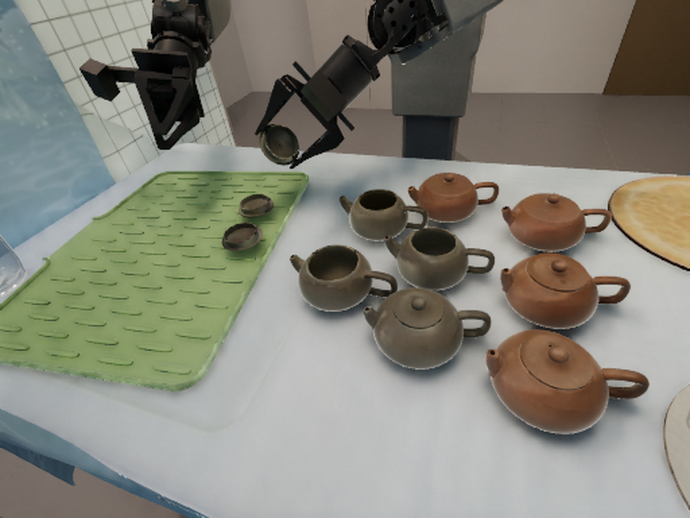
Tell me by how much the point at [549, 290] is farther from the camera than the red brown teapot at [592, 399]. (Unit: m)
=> 0.068
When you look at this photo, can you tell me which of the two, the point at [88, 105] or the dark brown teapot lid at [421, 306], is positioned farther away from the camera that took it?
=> point at [88, 105]
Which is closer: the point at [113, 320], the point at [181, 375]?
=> point at [181, 375]
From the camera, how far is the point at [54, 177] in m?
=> 0.579
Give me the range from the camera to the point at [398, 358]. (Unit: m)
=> 0.302
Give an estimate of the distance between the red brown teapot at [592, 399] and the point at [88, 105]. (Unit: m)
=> 0.820
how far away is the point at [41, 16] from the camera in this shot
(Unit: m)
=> 0.536
